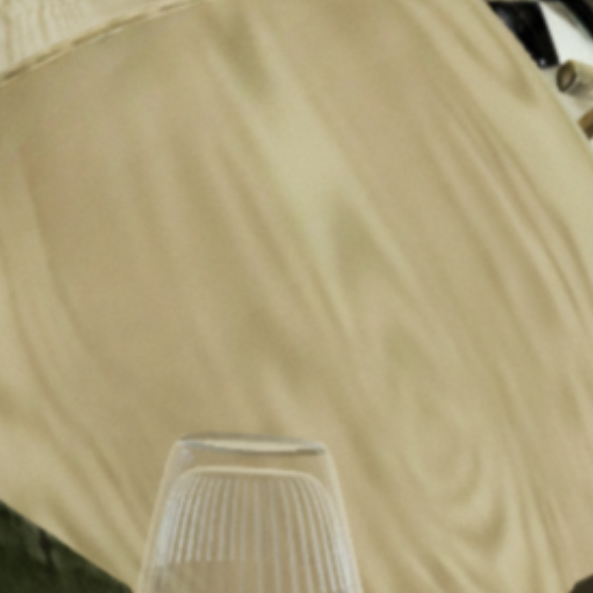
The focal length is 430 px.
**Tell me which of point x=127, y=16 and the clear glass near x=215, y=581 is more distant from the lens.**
point x=127, y=16

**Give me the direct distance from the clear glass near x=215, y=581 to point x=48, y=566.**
6.6 centimetres

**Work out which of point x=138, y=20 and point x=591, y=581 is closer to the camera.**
point x=591, y=581

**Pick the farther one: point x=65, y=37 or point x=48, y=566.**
point x=65, y=37

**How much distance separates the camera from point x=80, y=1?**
22.4 centimetres

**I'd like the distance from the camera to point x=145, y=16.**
22.9 centimetres

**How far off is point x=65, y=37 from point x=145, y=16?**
5.3 centimetres

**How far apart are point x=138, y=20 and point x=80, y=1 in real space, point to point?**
5.2 centimetres

